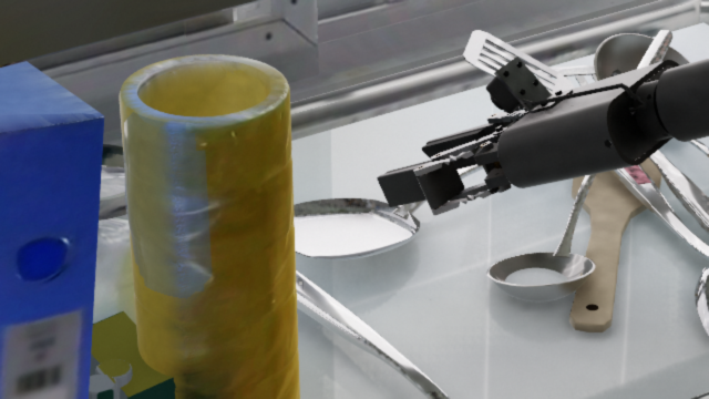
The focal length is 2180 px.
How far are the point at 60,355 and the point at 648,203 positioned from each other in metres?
0.624

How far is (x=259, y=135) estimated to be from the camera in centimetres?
123.4

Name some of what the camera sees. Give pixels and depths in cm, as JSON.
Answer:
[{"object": "plain steel ladle", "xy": [567, 266], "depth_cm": 160.8}, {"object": "steel slotted turner", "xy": [474, 45], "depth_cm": 174.6}]

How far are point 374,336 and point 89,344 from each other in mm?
336

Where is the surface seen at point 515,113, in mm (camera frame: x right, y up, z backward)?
(108, 58, -1466)

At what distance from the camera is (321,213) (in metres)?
1.666

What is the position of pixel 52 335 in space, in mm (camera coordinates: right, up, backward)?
(-162, -73, -1171)

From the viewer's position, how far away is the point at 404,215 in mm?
1667

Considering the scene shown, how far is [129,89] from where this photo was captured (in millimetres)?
1258

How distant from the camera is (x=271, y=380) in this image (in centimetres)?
131.9

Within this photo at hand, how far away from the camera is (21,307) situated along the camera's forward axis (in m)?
1.152

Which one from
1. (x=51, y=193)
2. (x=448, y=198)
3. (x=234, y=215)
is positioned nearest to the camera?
(x=51, y=193)

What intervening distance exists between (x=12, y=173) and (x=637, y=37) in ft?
2.800

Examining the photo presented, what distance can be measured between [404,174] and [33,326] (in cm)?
38.0

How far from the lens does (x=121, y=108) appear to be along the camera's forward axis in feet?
4.099

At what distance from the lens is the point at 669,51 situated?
185.7cm

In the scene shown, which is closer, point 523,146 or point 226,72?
point 226,72

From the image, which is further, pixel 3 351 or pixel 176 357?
pixel 176 357
